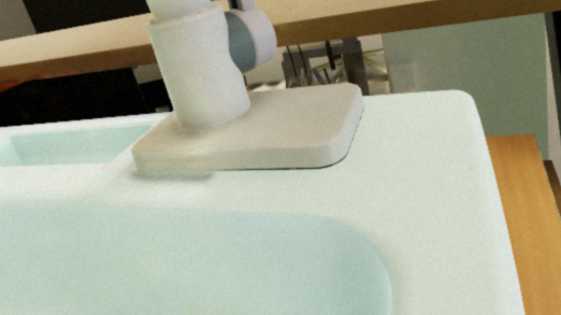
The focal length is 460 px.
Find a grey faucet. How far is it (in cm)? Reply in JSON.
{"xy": [313, 120], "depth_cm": 15.2}
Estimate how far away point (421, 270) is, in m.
0.093
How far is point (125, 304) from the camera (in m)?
0.163
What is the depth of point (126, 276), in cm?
15.7
